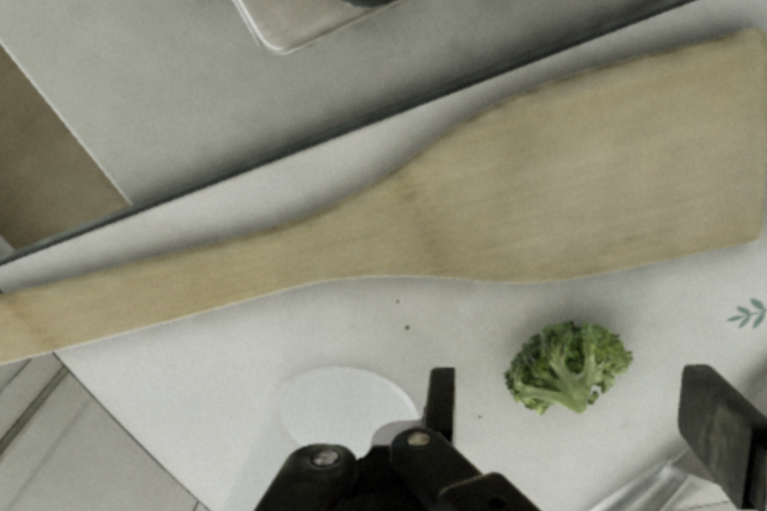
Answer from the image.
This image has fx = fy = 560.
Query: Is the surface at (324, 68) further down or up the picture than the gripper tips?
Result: up
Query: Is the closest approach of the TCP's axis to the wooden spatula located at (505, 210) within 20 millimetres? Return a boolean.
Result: false
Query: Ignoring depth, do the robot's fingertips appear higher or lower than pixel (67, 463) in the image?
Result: higher
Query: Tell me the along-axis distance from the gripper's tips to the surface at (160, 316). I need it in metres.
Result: 0.021 metres
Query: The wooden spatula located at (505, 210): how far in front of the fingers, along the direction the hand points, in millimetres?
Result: 9 millimetres
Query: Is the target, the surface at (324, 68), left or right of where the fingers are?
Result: left
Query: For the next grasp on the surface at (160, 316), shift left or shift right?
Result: left
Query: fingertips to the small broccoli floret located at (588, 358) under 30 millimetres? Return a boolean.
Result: true
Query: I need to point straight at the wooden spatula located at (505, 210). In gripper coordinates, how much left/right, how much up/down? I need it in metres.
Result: 0.019 metres left, 0.052 metres up
